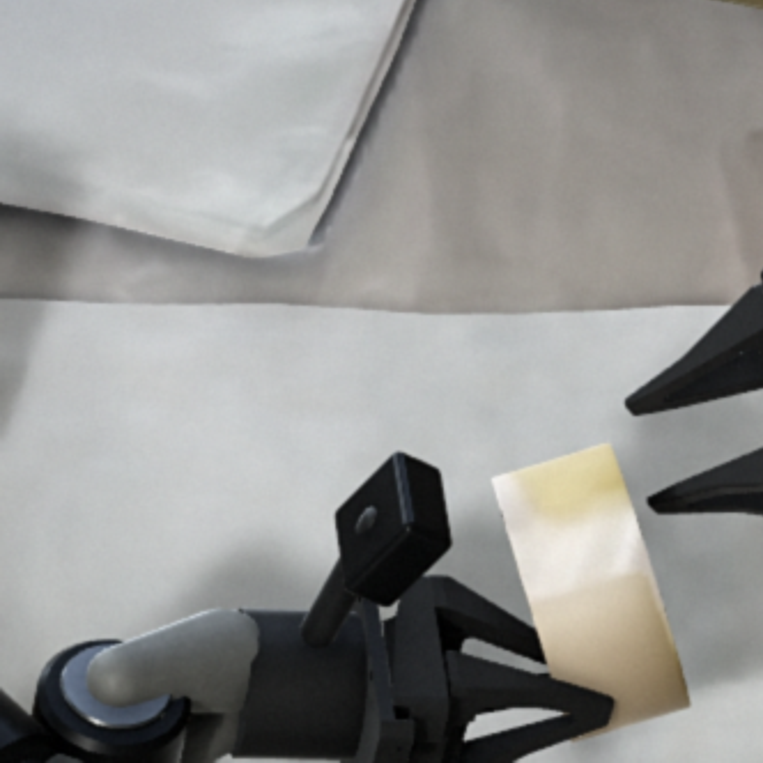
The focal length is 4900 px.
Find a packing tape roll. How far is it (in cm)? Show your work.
Location: (617, 653)
Endpoints: (552, 459), (632, 723)
Apparent size = √((632 − 552)² + (723 − 459)²) = 276 px
Physical size ≈ 10.8 cm
Depth = focal length × physical size / apparent size = 4900 × 10.8 / 276 = 191.7 cm
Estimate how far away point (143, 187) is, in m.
2.218
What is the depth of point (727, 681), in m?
2.120
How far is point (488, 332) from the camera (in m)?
2.195
